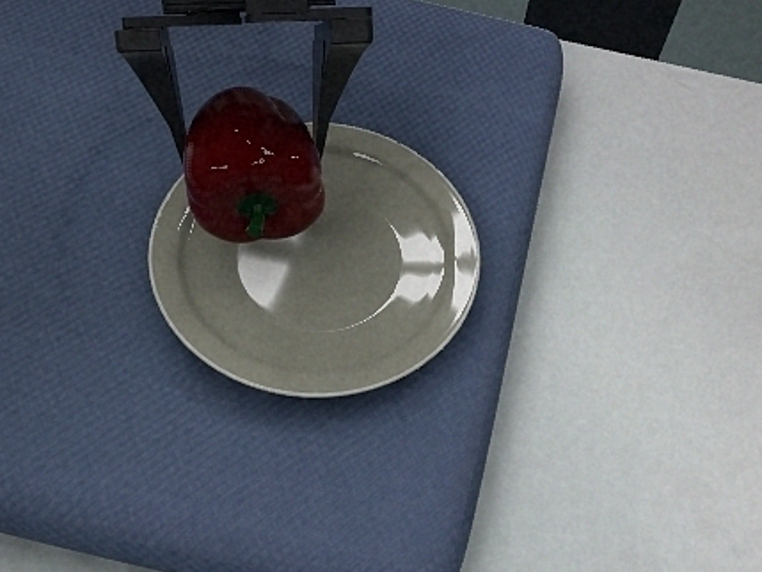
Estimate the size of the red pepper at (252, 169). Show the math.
Real size ≈ 8.7 cm
Endpoints: (240, 85), (262, 239)
Size in the image = √((262 - 240)² + (239 - 85)²) = 156 px
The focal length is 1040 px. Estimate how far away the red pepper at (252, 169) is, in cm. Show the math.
Depth = focal length · real size / size in the image = 1040 · 8.7 / 156 = 58.0 cm
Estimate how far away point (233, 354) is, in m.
0.578
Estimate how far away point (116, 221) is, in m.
0.635
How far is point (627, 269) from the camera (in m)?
0.707
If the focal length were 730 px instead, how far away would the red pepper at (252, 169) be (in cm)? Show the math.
Depth = focal length · real size / size in the image = 730 · 8.7 / 156 = 40.7 cm
